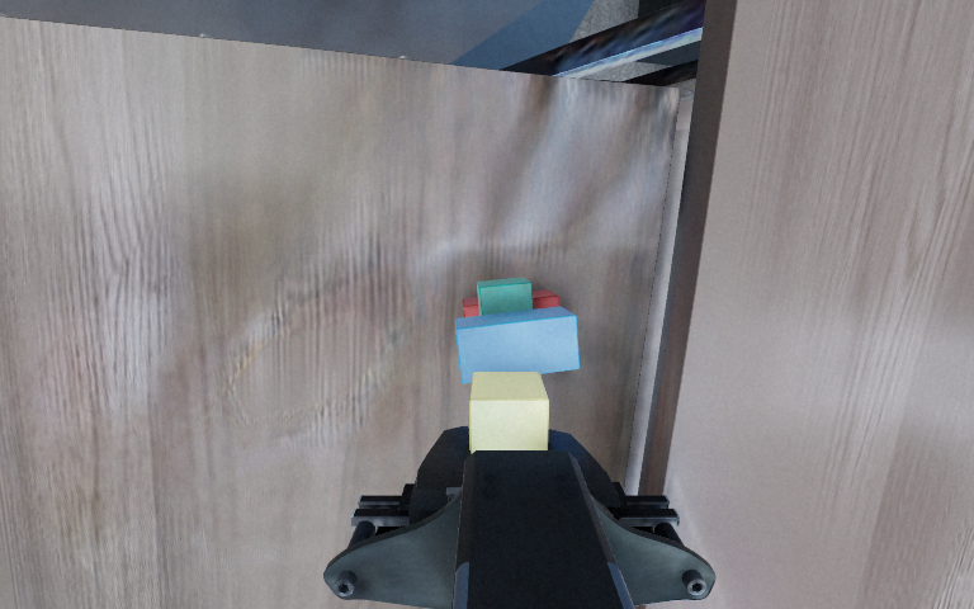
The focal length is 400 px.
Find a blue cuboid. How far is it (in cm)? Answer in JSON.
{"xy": [488, 348], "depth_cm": 19.8}
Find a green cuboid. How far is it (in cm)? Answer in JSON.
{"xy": [506, 300], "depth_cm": 22.4}
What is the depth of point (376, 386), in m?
0.29
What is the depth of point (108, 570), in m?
0.29
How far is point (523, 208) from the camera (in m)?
0.27
